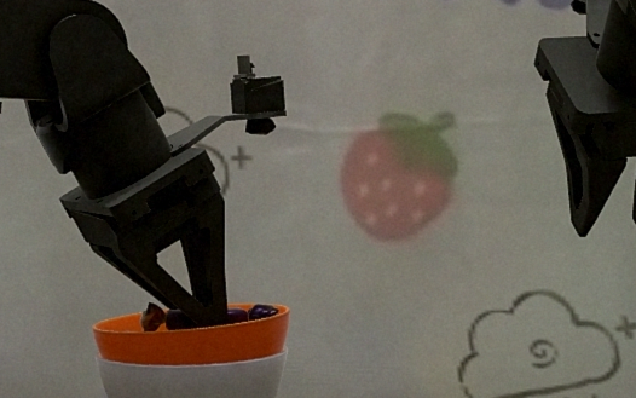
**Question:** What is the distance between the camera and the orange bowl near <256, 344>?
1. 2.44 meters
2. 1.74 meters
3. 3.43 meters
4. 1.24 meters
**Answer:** 4

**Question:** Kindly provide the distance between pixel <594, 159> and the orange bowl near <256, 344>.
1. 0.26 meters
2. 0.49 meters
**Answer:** 1

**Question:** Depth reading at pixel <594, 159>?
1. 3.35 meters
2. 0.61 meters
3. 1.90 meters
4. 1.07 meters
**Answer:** 4

